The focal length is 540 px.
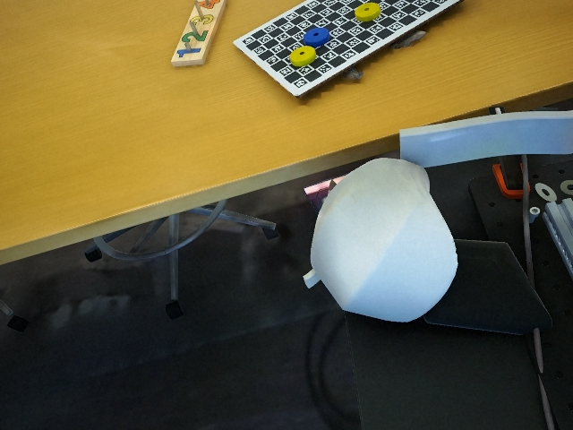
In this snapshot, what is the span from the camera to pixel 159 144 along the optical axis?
74.8 centimetres

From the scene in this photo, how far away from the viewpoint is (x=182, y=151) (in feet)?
2.391

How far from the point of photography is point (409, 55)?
74.4 cm

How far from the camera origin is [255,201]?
198.2cm

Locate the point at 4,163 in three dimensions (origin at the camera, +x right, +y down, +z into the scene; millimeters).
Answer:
(-419, -76, 800)

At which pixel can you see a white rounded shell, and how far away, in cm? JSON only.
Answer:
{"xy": [391, 212], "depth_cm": 39.4}

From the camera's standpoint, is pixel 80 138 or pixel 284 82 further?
pixel 80 138

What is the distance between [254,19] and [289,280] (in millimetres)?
1017

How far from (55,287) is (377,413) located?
175.7 cm

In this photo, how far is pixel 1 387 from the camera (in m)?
1.746

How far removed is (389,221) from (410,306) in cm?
8.2

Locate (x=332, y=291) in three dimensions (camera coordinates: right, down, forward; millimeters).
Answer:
(39, 65, 461)

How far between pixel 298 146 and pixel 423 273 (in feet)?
1.057

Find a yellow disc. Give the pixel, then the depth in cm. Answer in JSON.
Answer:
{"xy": [306, 59], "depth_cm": 74.3}

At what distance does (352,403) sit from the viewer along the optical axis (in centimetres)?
147.0

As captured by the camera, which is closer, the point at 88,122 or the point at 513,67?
the point at 513,67

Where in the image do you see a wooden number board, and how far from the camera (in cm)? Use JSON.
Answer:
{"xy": [192, 48], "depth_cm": 85.0}

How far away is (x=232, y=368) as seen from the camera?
63.32 inches

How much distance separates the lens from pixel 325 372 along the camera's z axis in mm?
1539

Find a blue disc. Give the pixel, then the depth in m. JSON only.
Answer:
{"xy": [312, 39], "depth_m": 0.771}

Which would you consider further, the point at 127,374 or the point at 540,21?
the point at 127,374
